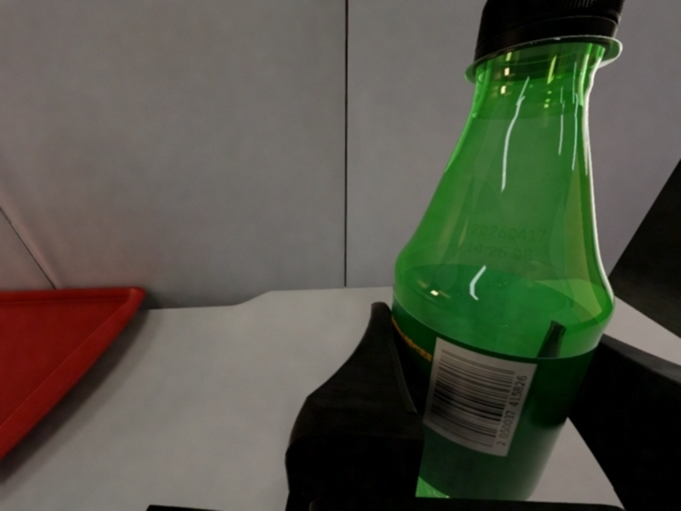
- real distance the point at 46,148 to the point at 130,239: 5 in
- the point at 417,17 camera depth: 9 in
- the point at 294,144 range from camera: 11 in
- the point at 614,348 distance from viewpoint: 3 in
- estimated depth of the point at 439,65: 10 in
- the point at 46,148 depth: 11 in
